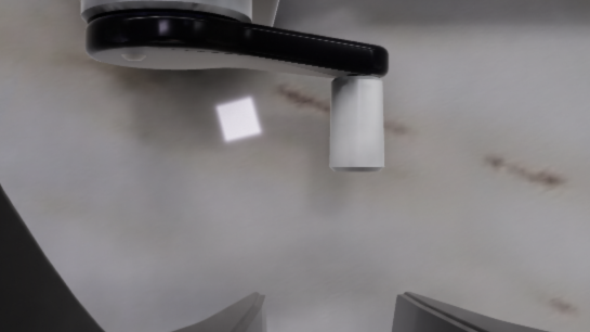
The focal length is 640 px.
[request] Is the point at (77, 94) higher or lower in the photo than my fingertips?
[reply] higher
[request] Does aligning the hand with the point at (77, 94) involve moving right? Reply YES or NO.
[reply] NO
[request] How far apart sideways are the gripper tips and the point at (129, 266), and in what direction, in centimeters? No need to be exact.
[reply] left: 5 centimeters
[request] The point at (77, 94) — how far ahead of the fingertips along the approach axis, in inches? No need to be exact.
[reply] 3 inches
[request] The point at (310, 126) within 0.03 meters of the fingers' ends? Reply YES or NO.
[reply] NO
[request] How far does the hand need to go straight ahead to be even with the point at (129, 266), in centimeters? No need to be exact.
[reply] 4 centimeters
